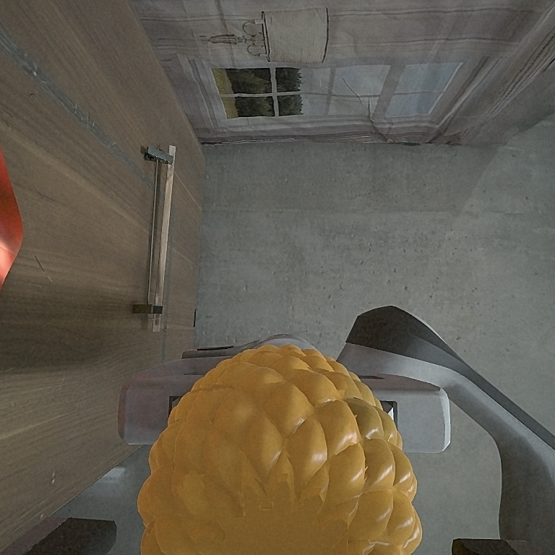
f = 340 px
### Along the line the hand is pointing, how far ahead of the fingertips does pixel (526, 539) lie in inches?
10.3

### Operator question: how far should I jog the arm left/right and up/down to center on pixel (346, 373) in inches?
0.9 right and 1.4 up

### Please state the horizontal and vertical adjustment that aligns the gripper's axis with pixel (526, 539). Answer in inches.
8.4 right and 5.3 down

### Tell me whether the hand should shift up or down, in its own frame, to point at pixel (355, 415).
up

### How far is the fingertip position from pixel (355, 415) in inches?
1.5

